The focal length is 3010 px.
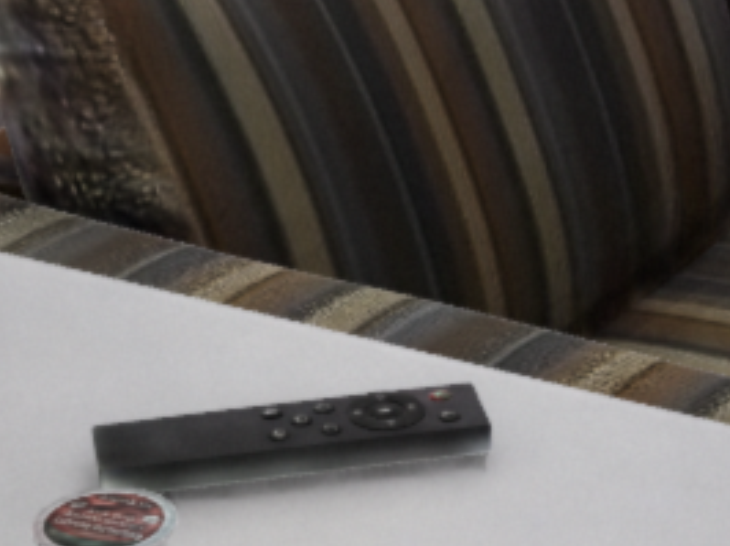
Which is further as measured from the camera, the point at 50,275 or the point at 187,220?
the point at 187,220

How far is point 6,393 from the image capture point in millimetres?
1225

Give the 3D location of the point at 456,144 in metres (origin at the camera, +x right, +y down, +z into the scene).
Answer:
(0.052, -0.072, 1.691)

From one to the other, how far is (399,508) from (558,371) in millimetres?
239

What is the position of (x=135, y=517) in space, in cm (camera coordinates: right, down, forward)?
(-7.8, 8.4, 102.7)

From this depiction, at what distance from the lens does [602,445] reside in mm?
1158

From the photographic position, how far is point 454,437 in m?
1.144

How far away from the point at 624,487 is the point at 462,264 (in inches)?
22.16

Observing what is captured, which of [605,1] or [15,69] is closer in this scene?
[15,69]

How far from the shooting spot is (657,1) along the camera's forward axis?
6.159 ft

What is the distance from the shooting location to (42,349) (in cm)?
126.1

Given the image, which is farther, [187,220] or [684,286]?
[684,286]

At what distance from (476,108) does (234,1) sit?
0.637ft

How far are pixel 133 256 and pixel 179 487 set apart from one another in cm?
35.8

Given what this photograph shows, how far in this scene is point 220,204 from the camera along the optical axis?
1.549 m

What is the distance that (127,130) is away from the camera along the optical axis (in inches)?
60.20

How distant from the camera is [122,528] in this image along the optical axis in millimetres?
1021
